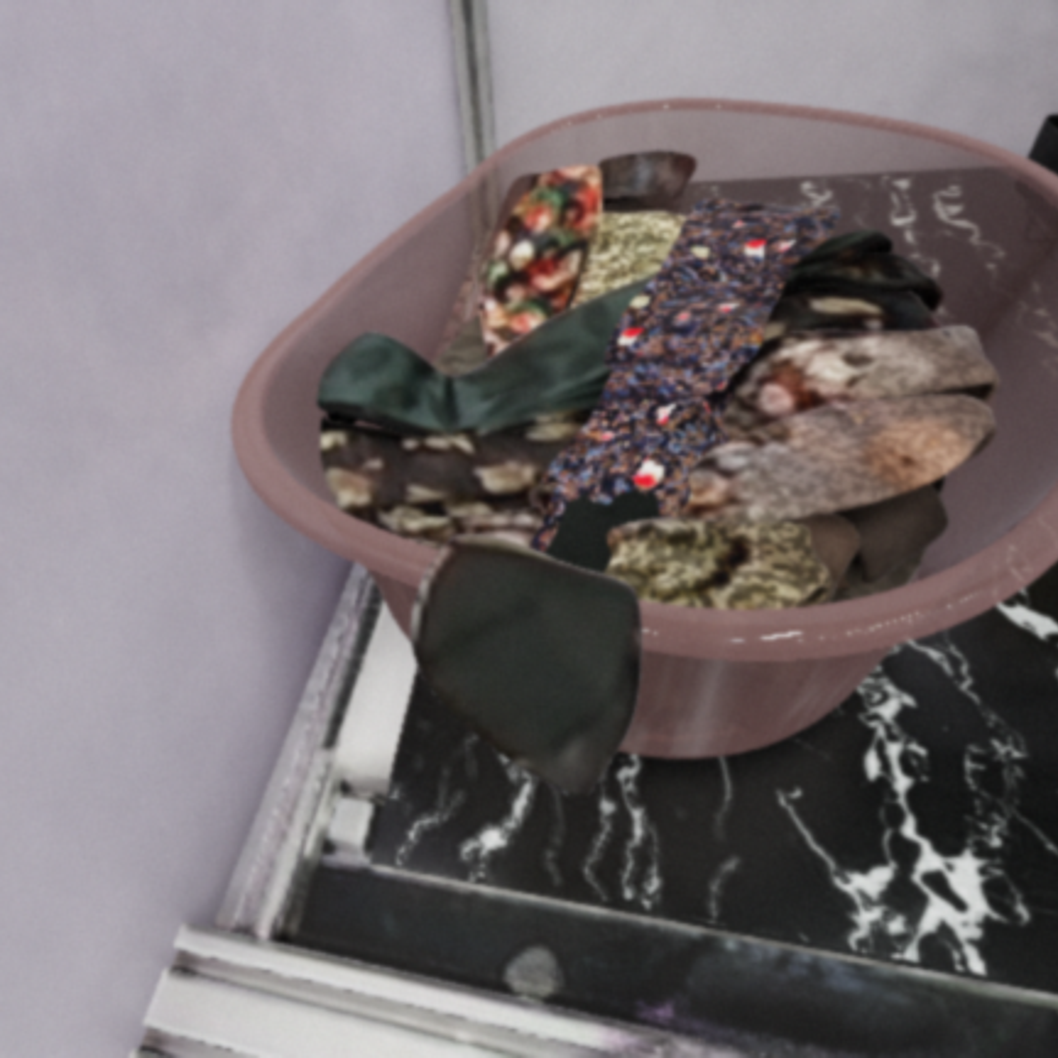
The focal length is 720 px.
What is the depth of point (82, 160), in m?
0.242
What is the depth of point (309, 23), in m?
0.393
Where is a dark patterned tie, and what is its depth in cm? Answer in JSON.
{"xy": [650, 434], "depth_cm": 32.6}
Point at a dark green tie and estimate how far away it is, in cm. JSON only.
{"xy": [540, 358], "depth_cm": 39.9}
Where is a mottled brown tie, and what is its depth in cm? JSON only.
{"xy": [841, 454], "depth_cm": 30.8}
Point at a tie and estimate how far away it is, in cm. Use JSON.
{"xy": [549, 667], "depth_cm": 21.4}
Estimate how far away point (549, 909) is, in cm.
32.6
